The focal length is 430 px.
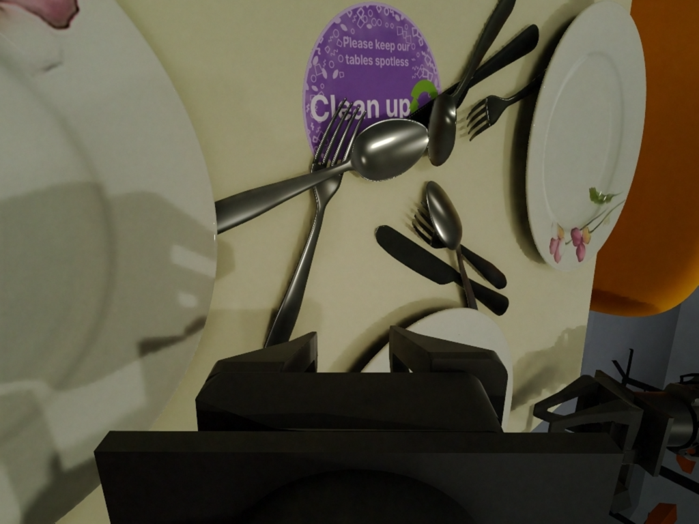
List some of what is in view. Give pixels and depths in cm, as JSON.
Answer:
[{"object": "white floral plate", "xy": [569, 114], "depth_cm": 43.6}, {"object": "fork", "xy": [291, 302], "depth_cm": 26.9}, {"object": "steel spoon", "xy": [388, 155], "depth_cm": 29.2}, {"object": "steel knife", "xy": [392, 239], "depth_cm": 32.2}]

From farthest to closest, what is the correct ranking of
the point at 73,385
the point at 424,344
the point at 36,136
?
the point at 73,385
the point at 36,136
the point at 424,344

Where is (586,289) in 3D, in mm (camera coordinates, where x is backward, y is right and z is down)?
(-594, 327, 38)

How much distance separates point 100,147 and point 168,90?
0.120ft

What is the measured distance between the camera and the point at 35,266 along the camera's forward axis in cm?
17.8

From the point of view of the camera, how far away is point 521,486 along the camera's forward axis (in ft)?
0.280

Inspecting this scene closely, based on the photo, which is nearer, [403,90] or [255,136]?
[255,136]

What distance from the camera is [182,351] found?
0.212 m

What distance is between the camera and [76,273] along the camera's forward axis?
18.8cm

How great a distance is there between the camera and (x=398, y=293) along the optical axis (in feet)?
1.123

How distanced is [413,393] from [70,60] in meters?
0.171

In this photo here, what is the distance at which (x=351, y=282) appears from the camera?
0.308 meters

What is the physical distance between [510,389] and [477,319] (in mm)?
124

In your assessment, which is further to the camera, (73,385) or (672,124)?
(672,124)

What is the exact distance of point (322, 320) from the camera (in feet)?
0.976

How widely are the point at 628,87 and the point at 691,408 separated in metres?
0.360

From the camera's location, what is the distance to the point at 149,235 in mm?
194

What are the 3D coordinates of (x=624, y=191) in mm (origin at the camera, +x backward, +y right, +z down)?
(-543, 346, -89)
